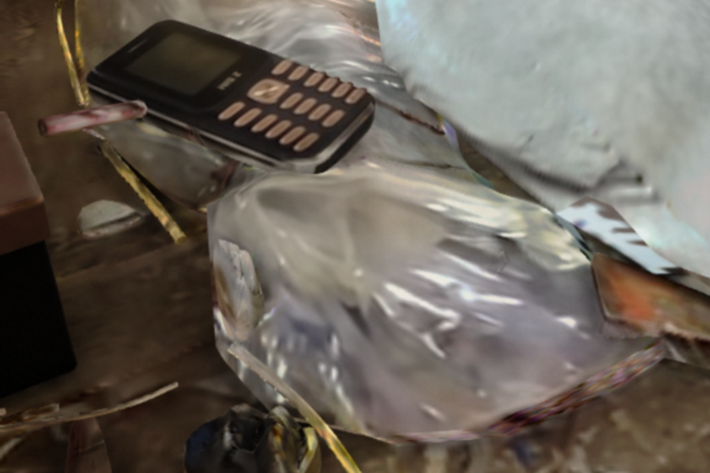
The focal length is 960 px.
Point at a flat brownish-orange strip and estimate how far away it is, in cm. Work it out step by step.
Pixel: (702, 325)
Opposite edges: (674, 360), (700, 291)
Apparent size = √((700 − 674)² + (360 − 291)²) = 74 px
True size ≈ 2.7 cm
Depth = focal length × true size ÷ apparent size = 960 × 2.7 ÷ 74 = 35.0 cm
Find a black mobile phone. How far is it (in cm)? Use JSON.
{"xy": [177, 58], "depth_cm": 39.6}
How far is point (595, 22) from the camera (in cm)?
34.3
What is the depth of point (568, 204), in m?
0.327
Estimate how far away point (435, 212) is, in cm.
35.1
